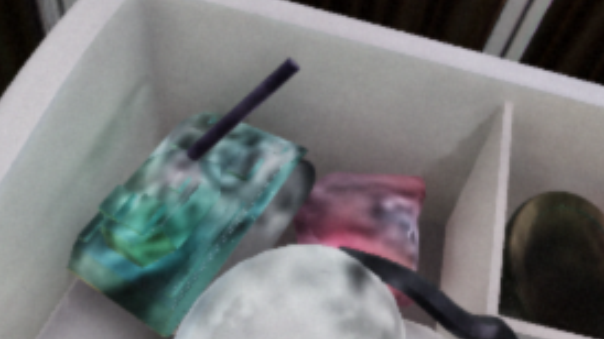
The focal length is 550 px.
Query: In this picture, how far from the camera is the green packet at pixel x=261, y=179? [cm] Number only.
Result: 11.9
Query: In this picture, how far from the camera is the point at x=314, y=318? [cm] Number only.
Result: 7.1
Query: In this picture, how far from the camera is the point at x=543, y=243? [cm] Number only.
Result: 10.1
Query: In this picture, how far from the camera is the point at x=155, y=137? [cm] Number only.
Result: 15.2
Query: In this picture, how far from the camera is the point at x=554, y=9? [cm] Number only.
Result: 59.7
